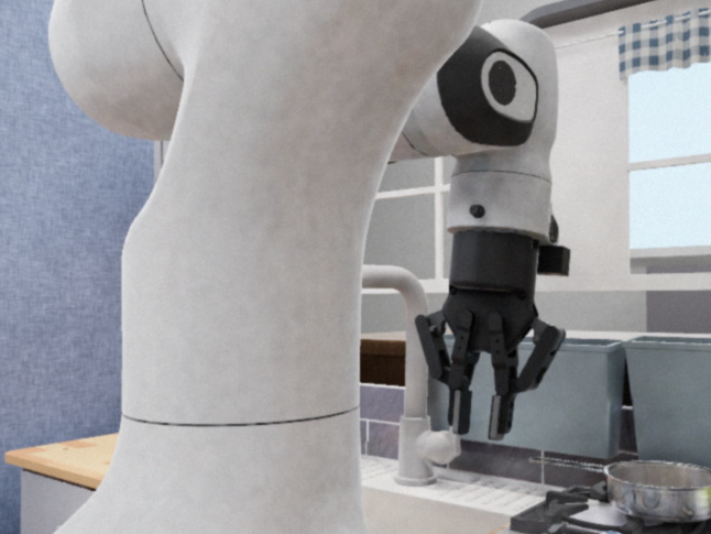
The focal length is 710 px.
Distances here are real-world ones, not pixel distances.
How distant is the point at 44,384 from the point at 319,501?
2.985 ft

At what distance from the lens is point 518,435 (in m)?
0.753

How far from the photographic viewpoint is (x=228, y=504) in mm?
279

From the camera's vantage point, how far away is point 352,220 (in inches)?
12.33

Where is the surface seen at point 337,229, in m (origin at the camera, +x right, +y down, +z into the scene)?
(-0.007, -0.016, 0.306)

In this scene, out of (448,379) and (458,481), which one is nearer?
(448,379)

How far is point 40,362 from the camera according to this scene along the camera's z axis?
1.084 metres

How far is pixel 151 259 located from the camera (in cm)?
30.1

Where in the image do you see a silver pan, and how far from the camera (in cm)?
(641,482), 61.8 cm

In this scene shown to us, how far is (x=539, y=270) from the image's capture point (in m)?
0.638

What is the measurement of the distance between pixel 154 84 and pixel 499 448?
608 millimetres

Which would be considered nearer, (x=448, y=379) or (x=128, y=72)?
(x=128, y=72)

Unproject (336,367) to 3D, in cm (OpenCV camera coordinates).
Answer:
(-0.8, 4.4, 31.1)

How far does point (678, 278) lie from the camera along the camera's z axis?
67.9 centimetres

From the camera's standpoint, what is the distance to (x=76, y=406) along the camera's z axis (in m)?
1.122

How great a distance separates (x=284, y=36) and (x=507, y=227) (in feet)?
1.112

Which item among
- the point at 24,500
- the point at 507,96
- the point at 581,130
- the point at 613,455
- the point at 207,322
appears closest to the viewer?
the point at 207,322

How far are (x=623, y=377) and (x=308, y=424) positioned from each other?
1.675 ft
